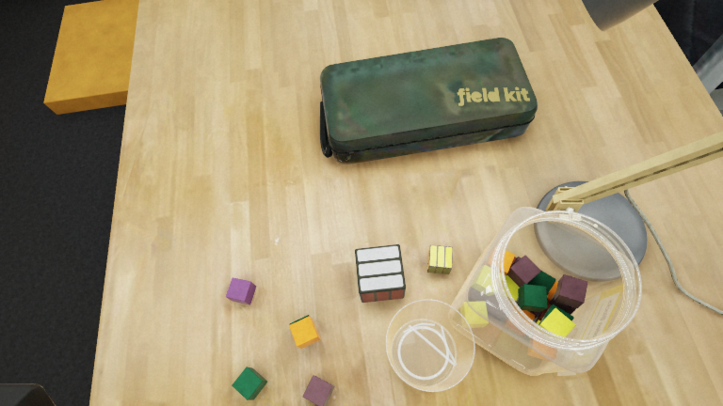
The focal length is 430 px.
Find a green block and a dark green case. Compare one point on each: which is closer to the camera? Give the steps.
Green block: at (532, 298), depth ≈ 48.1 cm
Dark green case: at (382, 87), depth ≈ 59.9 cm
Comparison: 48.1 < 59.9
Answer: green block
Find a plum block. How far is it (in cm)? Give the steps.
Location: (572, 288)
Opposite edges: (567, 305), (575, 278)
Apparent size = sqrt((575 - 567)^2 + (305 - 278)^2) = 28 px
Physical size ≈ 3.2 cm
Depth = focal length * physical size / apparent size = 430 * 3.2 / 28 = 49.1 cm
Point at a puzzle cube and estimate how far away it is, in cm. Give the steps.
Location: (377, 261)
Opposite edges: (356, 276), (403, 270)
Apparent size = sqrt((403 - 356)^2 + (276 - 270)^2) = 47 px
Physical size ≈ 5.5 cm
Depth = focal length * physical size / apparent size = 430 * 5.5 / 47 = 50.3 cm
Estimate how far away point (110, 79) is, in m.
1.564
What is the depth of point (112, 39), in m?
1.648
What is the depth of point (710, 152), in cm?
40.6
